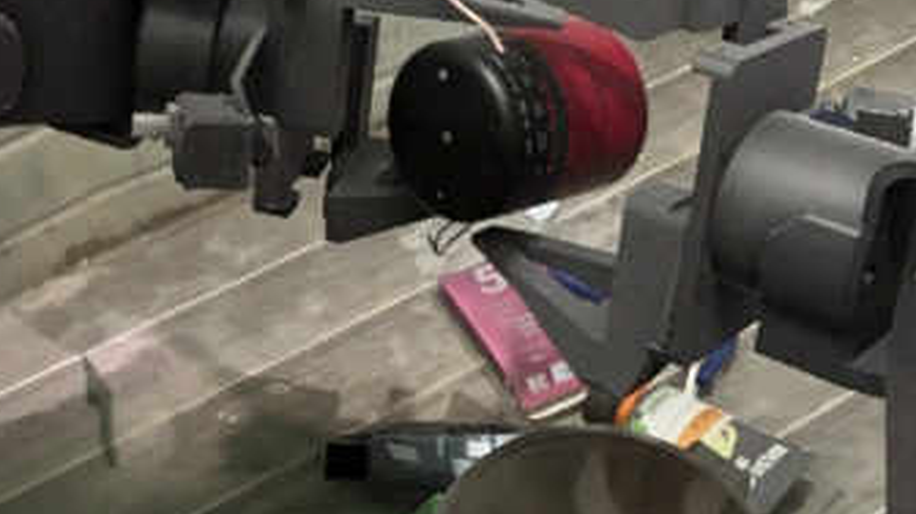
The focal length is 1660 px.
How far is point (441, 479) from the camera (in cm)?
85.2
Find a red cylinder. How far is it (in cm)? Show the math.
Location: (613, 105)
Opposite edges: (563, 21), (592, 191)
Apparent size = √((592 - 563)² + (191 - 21)²) = 172 px
Physical size ≈ 6.2 cm
Depth = focal length × physical size / apparent size = 1660 × 6.2 / 172 = 59.8 cm
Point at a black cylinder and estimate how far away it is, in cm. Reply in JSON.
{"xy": [455, 110], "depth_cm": 56.9}
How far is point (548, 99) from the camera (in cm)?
56.7
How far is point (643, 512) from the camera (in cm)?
72.8
